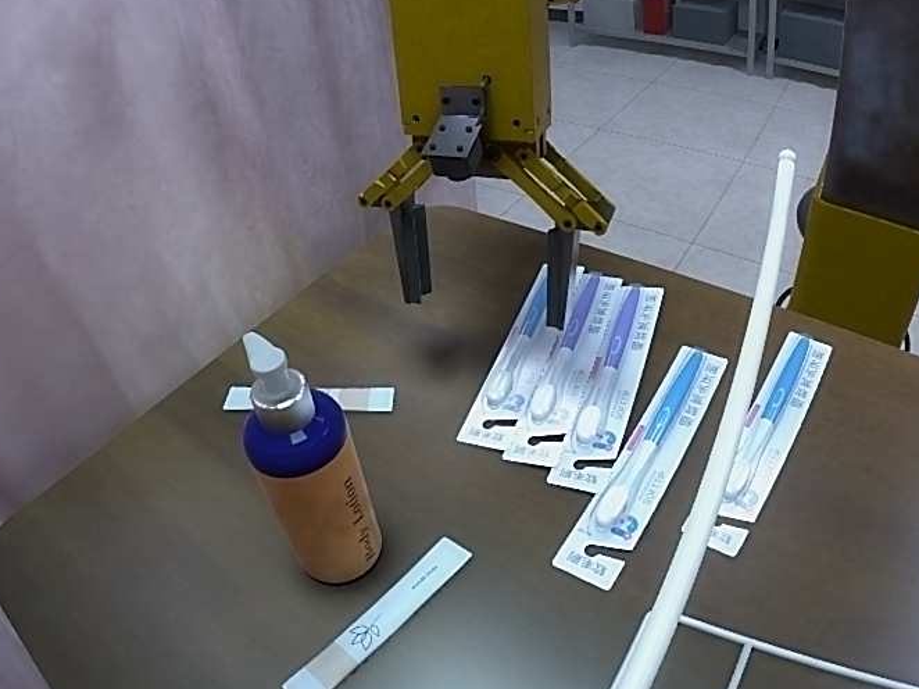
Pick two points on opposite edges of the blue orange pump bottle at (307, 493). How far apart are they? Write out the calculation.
Real size ≈ 5.4 cm
Opposite edges: (270, 507), (362, 474)
Apparent size = √((362 - 270)² + (507 - 474)²) = 98 px
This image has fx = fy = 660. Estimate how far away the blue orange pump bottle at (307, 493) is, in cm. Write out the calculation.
Depth = focal length · real size / apparent size = 660 · 5.4 / 98 = 36.4 cm
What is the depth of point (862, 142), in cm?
53.8
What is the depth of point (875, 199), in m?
0.557
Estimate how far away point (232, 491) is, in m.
0.465
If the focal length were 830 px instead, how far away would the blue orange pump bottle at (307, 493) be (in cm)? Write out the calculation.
Depth = focal length · real size / apparent size = 830 · 5.4 / 98 = 45.7 cm
